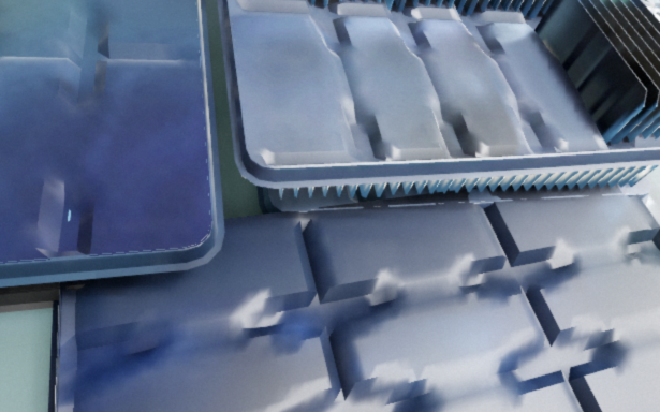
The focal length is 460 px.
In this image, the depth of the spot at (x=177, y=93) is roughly 28.7 cm.
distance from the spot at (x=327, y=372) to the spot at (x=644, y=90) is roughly 26.2 cm
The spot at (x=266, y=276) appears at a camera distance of 28.6 cm.
